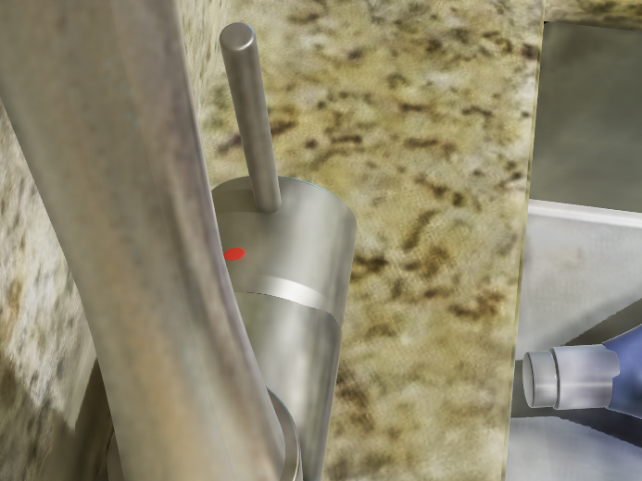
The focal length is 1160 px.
* **d(the tap handle near (281, 252), the surface at (119, 124)):** 176mm.
* **the tap handle near (281, 252) z-depth:** 310mm.
* **distance the surface at (251, 271) to the surface at (622, 171):** 310mm.
* **closer to camera (the surface at (470, 344) vs the surface at (251, 271)):** The surface at (251, 271).
